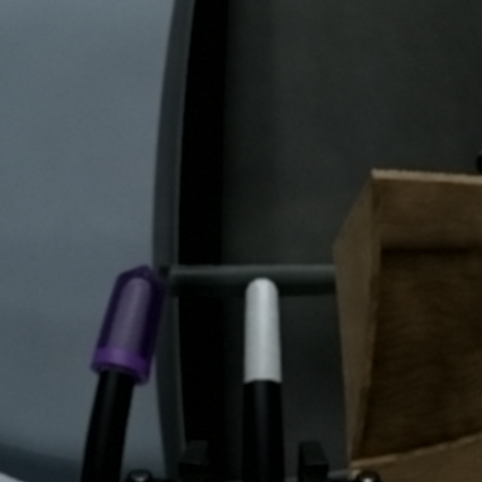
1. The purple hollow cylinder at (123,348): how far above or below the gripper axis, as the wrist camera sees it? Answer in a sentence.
The purple hollow cylinder at (123,348) is 36 mm up.
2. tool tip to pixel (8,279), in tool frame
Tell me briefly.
Approximately 322 mm left, 50 mm up and 250 mm forward.
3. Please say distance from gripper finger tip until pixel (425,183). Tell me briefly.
roughly 150 mm
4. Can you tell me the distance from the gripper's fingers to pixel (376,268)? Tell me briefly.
Estimated at 107 mm.
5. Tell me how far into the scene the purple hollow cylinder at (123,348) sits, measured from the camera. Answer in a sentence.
I'd say 136 mm.
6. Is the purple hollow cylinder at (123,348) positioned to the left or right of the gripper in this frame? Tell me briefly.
Should be left.
